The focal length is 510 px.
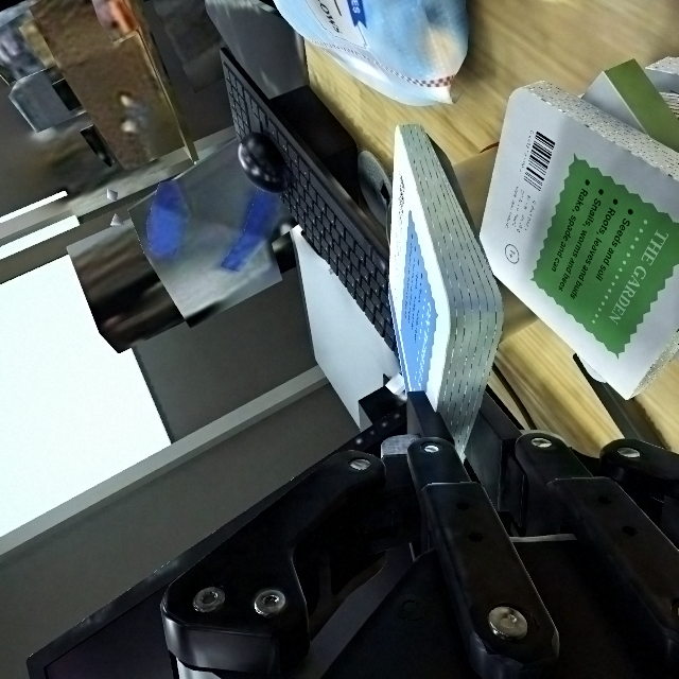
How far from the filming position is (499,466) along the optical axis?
135 millimetres

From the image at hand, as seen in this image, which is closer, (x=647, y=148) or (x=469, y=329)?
(x=469, y=329)

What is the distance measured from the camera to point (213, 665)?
0.08m

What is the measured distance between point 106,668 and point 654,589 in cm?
48.1

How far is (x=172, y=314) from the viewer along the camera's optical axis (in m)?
1.61

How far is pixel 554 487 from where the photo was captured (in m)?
0.10

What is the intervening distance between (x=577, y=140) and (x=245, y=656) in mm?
184

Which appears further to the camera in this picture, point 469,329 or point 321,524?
point 469,329

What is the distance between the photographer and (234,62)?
1.951ft

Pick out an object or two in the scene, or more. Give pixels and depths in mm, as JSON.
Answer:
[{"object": "book", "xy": [627, 96], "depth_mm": 172}, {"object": "mouse", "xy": [253, 153], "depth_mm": 573}, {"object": "black keyboard", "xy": [309, 188], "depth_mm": 540}]

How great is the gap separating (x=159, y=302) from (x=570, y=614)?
5.219 feet

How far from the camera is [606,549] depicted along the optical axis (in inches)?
3.27

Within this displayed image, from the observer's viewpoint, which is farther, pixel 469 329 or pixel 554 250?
pixel 554 250

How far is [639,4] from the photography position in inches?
8.72

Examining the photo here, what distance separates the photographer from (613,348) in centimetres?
20.3

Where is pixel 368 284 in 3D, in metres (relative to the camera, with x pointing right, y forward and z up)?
(0.029, 0.514, 0.055)

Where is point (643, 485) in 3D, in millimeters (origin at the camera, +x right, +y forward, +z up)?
(66, 112, -32)

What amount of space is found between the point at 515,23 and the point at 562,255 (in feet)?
0.53
